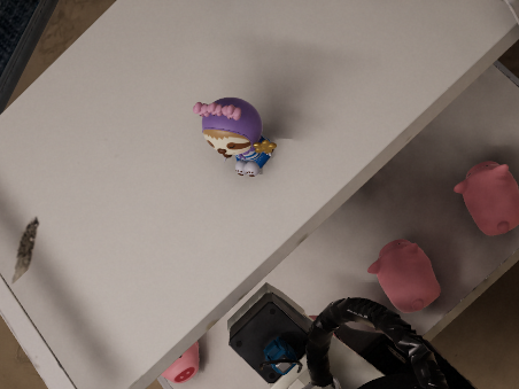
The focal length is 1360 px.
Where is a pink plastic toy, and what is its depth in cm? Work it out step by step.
Position in the image: (395, 278)
Edge pixels: (384, 246), (428, 305)
Size in the image = √((428 − 384)² + (305 − 246)²) = 74 px
Actual size ≈ 4.5 cm
Depth = focal length × actual size ÷ size in the image = 1360 × 4.5 ÷ 74 = 82.7 cm
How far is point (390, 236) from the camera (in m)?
0.824
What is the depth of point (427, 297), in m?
0.776
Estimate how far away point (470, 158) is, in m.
0.819
